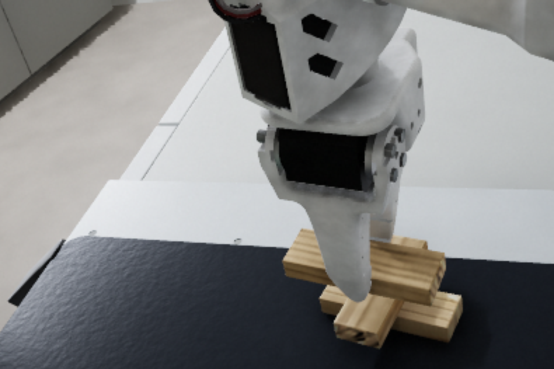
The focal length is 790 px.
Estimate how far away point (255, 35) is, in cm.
24.7
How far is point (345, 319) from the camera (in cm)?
35.7
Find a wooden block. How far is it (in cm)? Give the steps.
Position in the image: (393, 265)
Edges: (399, 300), (408, 246)
Span in the image = √((408 − 399)² + (300 − 246)²) = 55 px
True span ≈ 2.4 cm
Distance = focal length × true span ÷ span in the image = 790 × 2.4 ÷ 55 = 34.5 cm
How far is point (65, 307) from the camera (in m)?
0.446
